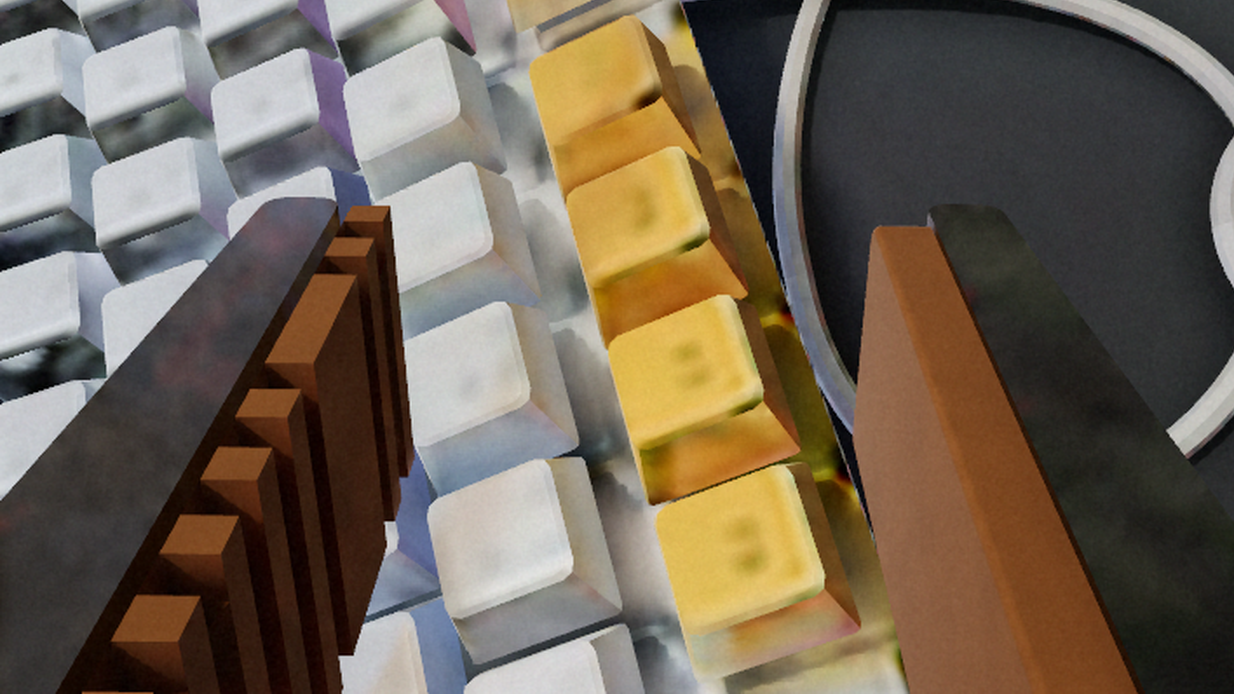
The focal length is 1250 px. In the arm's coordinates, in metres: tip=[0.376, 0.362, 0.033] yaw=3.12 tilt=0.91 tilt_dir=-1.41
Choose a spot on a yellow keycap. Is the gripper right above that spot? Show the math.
Yellow keycap: pixel (778, 534)
Where the gripper would land: (769, 521)
Offset right in the picture ~ 0.001 m
Offset up in the picture ~ -0.002 m
Picture right, in the arm's axes = (cos(yaw), sin(yaw)) = (cos(3.12), sin(3.12)) = (-1.000, 0.022)
Picture up, in the arm's axes = (-sin(yaw), cos(yaw)) = (-0.022, -1.000)
Move = offset right * picture right + offset up * picture up = 0.001 * (-1.000, 0.022) + (-0.002) * (-0.022, -1.000) = (-0.001, 0.002) m
New position = tip + move = (0.376, 0.362) + (-0.001, 0.002) = (0.375, 0.364) m
Length of the move = sqrt((-0.001)**2 + 0.002**2) = 0.002 m
Lined up (within 0.02 m)? 0.002 < 0.02, so yes
